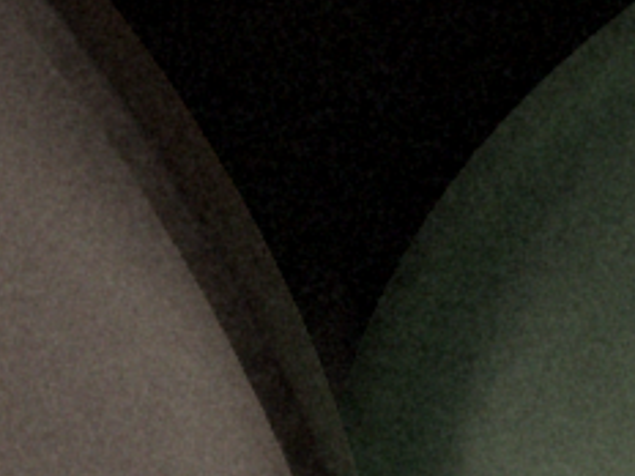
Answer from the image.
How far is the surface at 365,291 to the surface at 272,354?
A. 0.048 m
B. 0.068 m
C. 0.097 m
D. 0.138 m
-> C.
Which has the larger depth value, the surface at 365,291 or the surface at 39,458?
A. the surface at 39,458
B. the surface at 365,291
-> B.
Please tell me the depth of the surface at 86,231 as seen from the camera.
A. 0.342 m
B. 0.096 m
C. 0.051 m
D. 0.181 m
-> B.
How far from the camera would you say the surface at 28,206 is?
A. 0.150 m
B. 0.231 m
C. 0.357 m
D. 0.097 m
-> D.
